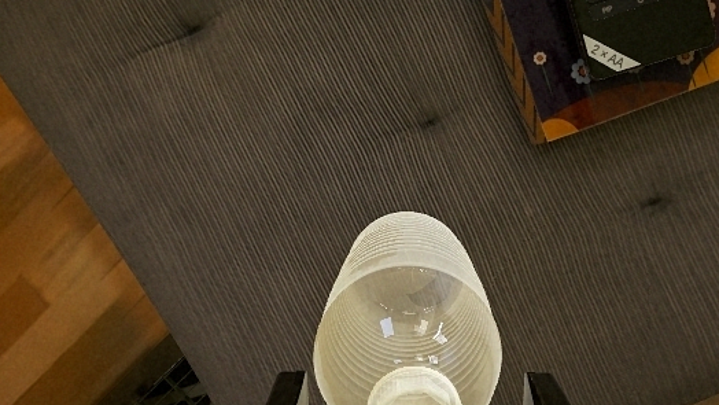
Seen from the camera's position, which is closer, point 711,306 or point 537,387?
point 537,387

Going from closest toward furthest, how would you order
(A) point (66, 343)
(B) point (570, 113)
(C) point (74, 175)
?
1. (B) point (570, 113)
2. (C) point (74, 175)
3. (A) point (66, 343)

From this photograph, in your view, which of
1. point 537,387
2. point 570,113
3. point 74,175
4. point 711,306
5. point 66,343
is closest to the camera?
point 537,387

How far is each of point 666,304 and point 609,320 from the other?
3.0 centimetres

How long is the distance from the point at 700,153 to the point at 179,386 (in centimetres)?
77.3

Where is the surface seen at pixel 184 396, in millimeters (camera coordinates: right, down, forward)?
(-232, 257, 920)

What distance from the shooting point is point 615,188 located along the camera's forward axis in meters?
0.355

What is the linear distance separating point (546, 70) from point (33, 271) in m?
0.822

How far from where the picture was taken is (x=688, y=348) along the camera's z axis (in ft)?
1.174

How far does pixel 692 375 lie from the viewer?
1.183 ft

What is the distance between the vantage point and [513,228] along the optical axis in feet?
1.190

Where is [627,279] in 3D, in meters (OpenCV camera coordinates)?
(0.142, 0.041, 0.358)

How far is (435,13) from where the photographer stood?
357 mm

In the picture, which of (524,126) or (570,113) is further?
(524,126)

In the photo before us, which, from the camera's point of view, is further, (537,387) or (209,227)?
(209,227)

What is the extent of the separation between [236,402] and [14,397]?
27.93 inches

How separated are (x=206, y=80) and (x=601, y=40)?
205 mm

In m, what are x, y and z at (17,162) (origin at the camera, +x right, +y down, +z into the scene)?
(-0.451, -0.052, 0.930)

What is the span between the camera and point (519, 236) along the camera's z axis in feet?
1.190

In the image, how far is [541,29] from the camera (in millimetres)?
323

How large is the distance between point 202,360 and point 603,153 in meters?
0.249

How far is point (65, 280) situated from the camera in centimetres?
93.4

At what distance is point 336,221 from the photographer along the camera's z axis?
14.77 inches
